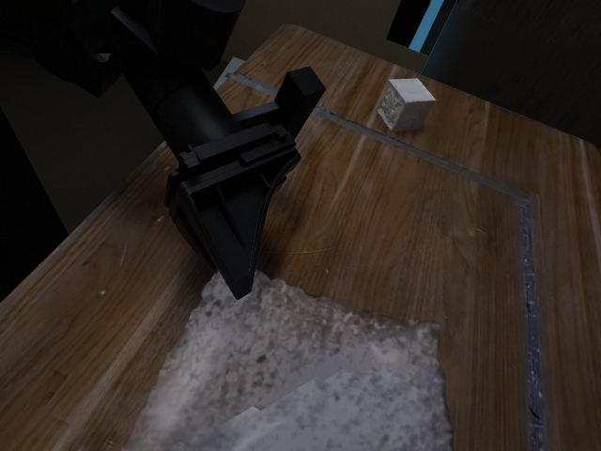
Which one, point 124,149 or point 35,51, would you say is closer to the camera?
point 35,51

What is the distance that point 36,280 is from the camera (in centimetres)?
31.9

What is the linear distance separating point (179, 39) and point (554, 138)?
63.9cm

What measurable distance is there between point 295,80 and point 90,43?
0.152 meters

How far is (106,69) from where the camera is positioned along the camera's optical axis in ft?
0.895

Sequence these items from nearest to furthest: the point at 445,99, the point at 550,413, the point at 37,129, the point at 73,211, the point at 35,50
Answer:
the point at 35,50 < the point at 550,413 < the point at 445,99 < the point at 73,211 < the point at 37,129

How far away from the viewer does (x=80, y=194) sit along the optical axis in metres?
1.396

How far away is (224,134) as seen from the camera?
274 millimetres

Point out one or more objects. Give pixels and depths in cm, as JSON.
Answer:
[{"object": "small white cube", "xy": [410, 111], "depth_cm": 52.5}]

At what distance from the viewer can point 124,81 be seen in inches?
71.77

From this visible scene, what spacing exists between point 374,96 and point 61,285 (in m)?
0.498

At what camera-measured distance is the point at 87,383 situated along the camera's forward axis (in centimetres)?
28.2

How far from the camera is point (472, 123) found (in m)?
0.604

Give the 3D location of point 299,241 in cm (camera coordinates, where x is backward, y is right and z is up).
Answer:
(-39.8, -0.2, -1.8)

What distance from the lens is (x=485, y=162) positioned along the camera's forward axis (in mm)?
549

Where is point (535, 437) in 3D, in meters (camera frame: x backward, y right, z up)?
(-0.325, 0.207, -0.187)

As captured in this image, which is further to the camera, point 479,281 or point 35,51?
point 479,281

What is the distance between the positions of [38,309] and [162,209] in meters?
0.139
